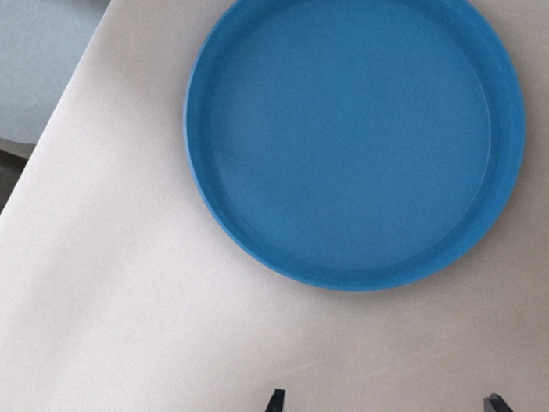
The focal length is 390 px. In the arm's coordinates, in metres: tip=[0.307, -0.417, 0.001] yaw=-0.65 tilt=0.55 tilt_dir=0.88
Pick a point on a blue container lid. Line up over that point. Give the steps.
Blue container lid: at (367, 66)
Where the gripper would land: (358, 337)
Error right in the image ≈ 0.005 m
Error up in the image ≈ 0.114 m
Image right, in the arm's axes = (cos(yaw), sin(yaw)) = (cos(-0.65), sin(-0.65)) = (0.796, -0.605)
Image up, in the arm's axes = (-sin(yaw), cos(yaw)) = (0.605, 0.796)
Move = error right × image right + error up × image up = 0.005 × (0.796, -0.605) + 0.114 × (0.605, 0.796) = (0.073, 0.088) m
Goal = tip + move = (0.307, -0.417) + (0.073, 0.088) = (0.380, -0.329) m
Length of the move = √(0.073² + 0.088²) = 0.114 m
Lined up before moving (within 0.02 m)? 0.114 ≥ 0.02, so no
